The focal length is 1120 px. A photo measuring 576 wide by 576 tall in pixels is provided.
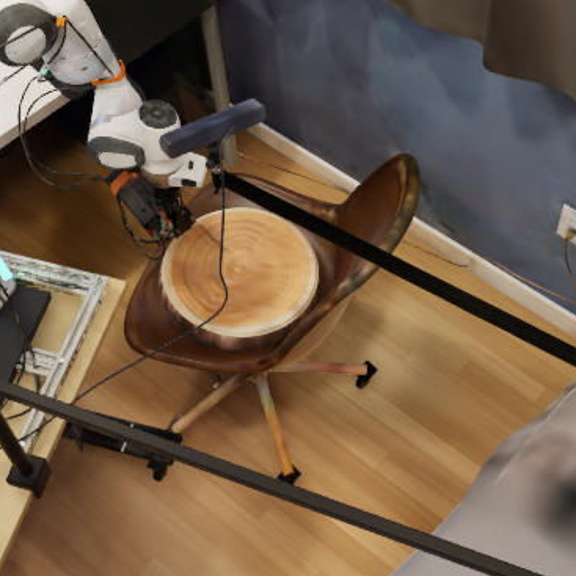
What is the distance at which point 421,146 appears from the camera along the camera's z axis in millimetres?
2877

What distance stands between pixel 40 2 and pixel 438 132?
1.248m

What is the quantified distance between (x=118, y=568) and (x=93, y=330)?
0.786 meters

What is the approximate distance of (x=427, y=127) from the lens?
2.801 metres

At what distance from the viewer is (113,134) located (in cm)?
208.1

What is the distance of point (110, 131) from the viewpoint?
2082 millimetres

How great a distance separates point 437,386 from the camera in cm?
290.6

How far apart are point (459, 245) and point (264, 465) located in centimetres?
79.8

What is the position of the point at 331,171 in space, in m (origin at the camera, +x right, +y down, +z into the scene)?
(0.125, -0.331, 3.218)

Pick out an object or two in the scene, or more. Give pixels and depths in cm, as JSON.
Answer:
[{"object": "brown chair", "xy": [338, 275], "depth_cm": 254.3}]

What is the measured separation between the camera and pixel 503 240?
2.925m

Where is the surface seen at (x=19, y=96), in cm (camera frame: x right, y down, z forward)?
(-60.7, -43.3, 252.5)

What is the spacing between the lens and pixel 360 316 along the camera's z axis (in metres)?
3.030

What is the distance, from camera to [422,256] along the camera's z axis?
3121mm

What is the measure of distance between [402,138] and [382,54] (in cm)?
27.2
